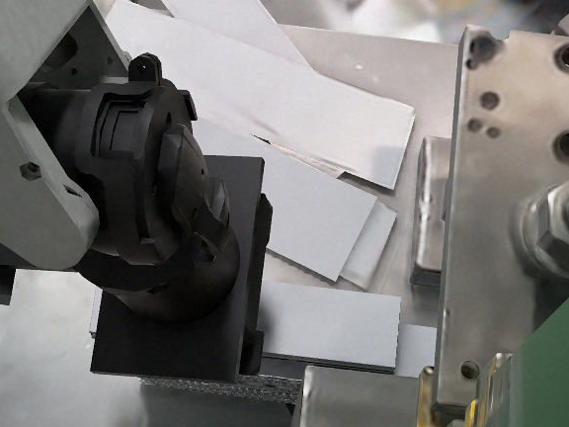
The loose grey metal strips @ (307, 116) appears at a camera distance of 33.1 inches.
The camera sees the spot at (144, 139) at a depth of 18.7 inches.
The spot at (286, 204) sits 32.4 inches from the camera.
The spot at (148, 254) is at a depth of 19.2 inches.
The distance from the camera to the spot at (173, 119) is 19.8 inches.
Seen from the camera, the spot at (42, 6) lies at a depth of 18.5 inches.
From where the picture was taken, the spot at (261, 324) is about 27.6 inches away.
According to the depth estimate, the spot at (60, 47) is 21.0 inches from the camera.
